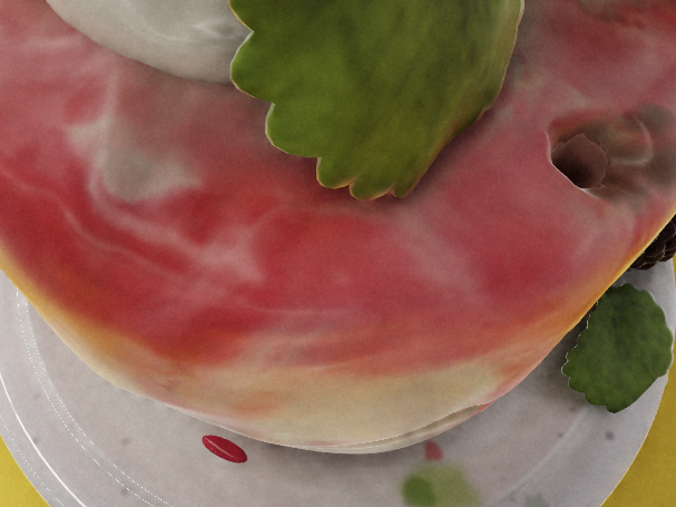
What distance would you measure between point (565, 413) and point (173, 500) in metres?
0.061

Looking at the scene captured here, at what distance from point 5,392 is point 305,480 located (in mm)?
48

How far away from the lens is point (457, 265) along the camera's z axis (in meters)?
0.037

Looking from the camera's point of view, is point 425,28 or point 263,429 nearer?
point 425,28

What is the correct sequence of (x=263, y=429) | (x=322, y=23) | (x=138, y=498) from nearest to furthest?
(x=322, y=23) → (x=263, y=429) → (x=138, y=498)

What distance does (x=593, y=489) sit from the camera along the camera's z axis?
0.083m

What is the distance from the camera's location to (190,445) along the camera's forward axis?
0.277ft

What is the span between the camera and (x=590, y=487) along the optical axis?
8.3cm

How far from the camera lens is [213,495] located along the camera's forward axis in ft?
0.266

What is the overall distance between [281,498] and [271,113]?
0.071m

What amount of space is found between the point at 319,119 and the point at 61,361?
79 millimetres

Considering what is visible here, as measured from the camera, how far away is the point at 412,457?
0.086 m

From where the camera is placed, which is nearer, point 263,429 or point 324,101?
point 324,101

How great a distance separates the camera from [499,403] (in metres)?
0.090

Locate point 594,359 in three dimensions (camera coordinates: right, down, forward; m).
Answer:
(0.040, 0.017, 0.088)

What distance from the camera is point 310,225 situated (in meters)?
0.036

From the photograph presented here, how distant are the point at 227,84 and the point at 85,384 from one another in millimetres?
66

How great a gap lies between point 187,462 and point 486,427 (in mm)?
47

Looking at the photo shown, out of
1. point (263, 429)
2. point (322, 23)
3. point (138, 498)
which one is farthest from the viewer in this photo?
point (138, 498)

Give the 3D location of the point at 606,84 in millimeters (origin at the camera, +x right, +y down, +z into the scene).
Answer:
(20, -13, 43)

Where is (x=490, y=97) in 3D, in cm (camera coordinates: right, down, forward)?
(1.1, -1.1, 3.9)

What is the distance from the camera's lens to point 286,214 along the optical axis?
0.036 metres
